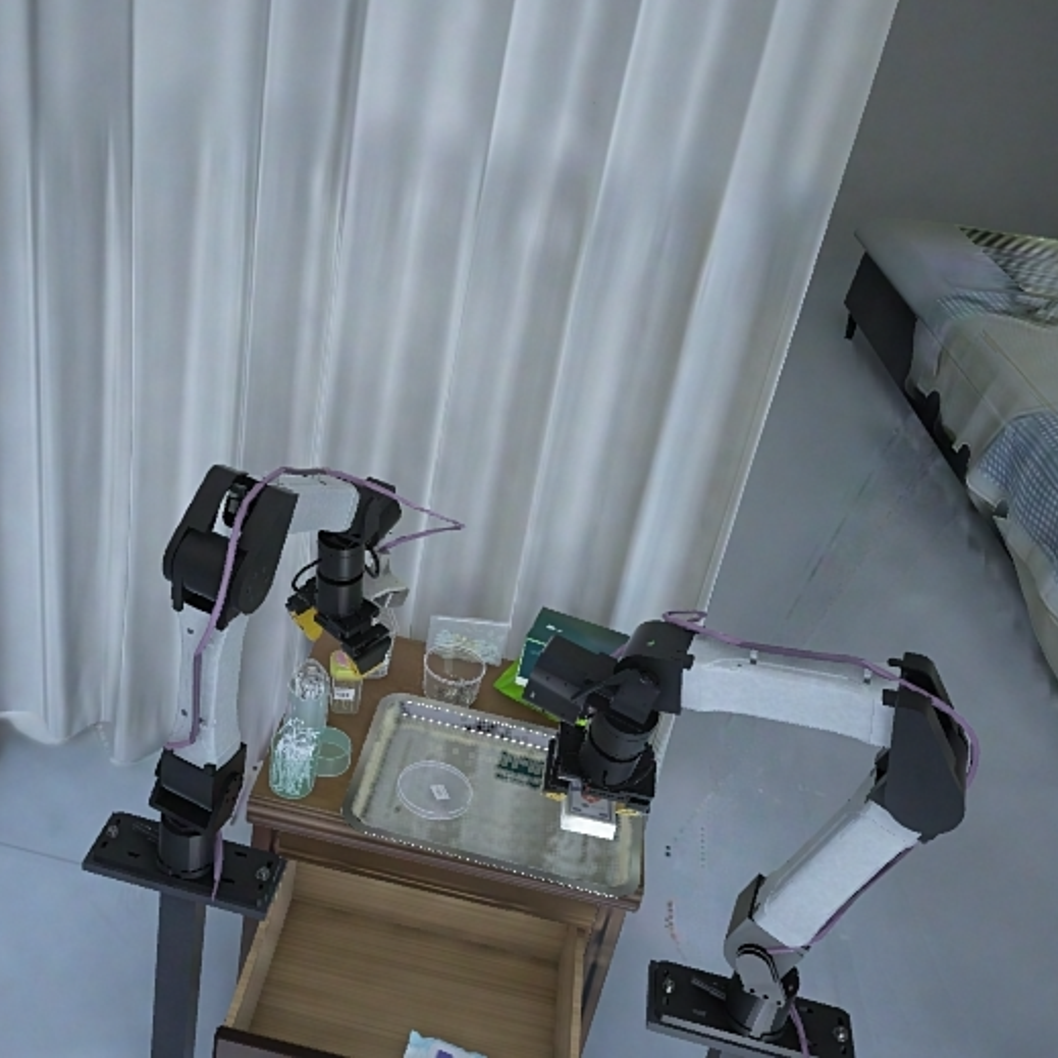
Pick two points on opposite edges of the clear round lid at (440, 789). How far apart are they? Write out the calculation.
Actual span ≈ 9.3 cm
Edge pixels: (398, 789), (472, 789)
Span in the image = 472 − 398 = 74 px
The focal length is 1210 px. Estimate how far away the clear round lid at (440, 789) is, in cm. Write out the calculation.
Distance = focal length × actual span / span in the image = 1210 × 9.3 / 74 = 152.1 cm
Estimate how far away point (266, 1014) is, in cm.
147.1
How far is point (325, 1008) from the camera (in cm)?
148.9
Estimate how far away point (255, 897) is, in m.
1.296
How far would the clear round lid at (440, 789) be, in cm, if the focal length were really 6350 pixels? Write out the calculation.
Distance = focal length × actual span / span in the image = 6350 × 9.3 / 74 = 798.0 cm
